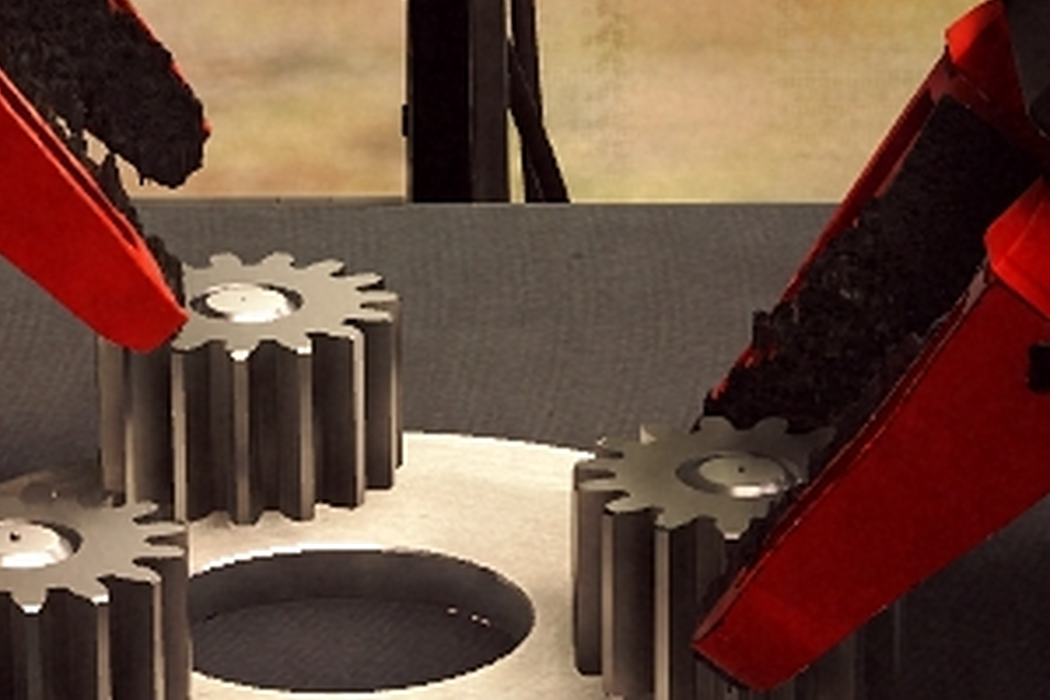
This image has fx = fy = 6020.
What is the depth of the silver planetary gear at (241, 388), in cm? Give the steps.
True size ≈ 4.2 cm
Edge pixels: (98, 388), (402, 388)
Size in pixels = 402 − 98 = 304 px
Distance from the camera = focal length × true size ÷ size in pixels = 6020 × 4.2 ÷ 304 = 83.2 cm
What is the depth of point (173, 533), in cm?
74.6
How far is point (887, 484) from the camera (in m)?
0.710
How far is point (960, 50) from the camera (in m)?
0.779
